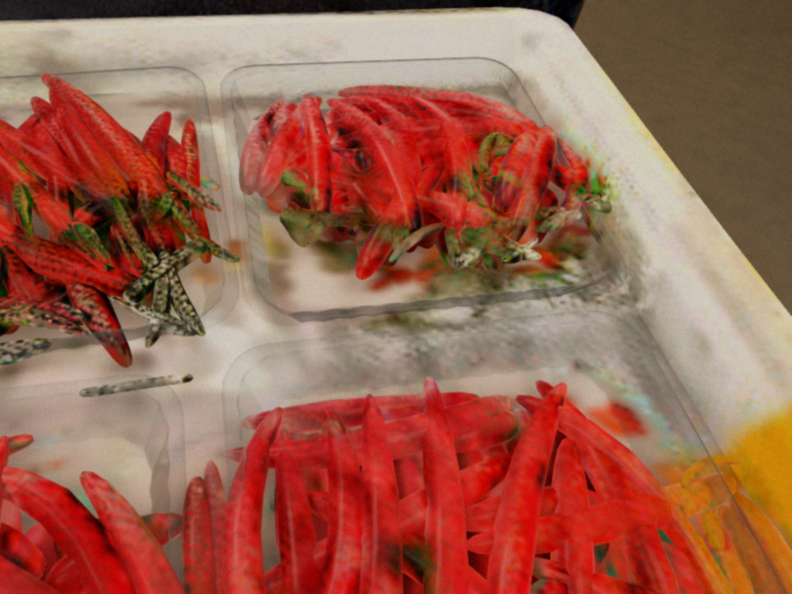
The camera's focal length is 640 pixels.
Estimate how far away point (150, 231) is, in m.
0.208
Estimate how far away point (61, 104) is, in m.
0.236
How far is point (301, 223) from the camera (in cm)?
21.0
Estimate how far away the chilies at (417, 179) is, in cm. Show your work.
Real size ≈ 12.7 cm
Endpoints: (246, 188), (587, 171)
Size in the image = √((587 - 246)² + (188 - 171)²) = 341 px
Distance from the camera = focal length × real size / size in the image = 640 × 12.7 / 341 = 23.8 cm
